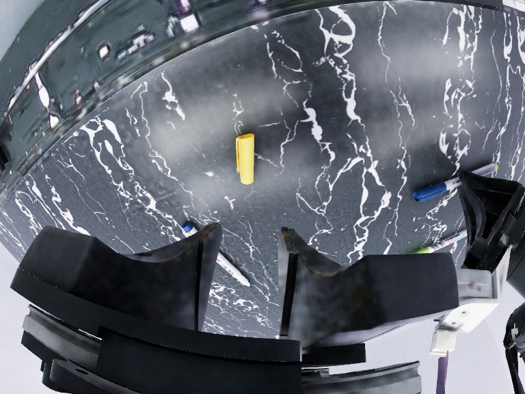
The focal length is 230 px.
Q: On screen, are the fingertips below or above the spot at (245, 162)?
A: The fingertips appear below the spot at (245, 162) in the photo.
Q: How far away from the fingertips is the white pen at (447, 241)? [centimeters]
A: Distance from the claw tips to the white pen at (447, 241) is estimated at 30.7 cm.
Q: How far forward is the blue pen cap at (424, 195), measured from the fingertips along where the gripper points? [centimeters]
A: In the pointing direction, the distance still to close between the jaws and the blue pen cap at (424, 195) is 6.1 cm.
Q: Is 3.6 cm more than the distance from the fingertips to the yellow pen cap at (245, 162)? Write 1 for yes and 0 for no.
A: 0
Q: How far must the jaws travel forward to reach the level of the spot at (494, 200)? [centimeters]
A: The along-axis distance from the fingertips to the spot at (494, 200) works out to 2.4 cm.
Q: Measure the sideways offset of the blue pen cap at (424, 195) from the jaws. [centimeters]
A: The left/right gap between the gripper fingers and the blue pen cap at (424, 195) measures 17.4 cm right.
